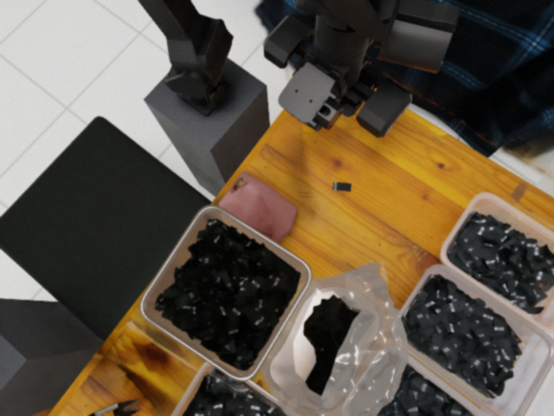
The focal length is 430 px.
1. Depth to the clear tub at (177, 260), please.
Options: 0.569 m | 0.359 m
0.569 m
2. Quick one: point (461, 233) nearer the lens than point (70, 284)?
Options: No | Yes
Yes
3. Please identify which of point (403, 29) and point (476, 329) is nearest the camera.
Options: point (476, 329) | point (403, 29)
point (403, 29)
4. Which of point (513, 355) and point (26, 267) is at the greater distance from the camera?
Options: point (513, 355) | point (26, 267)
point (26, 267)
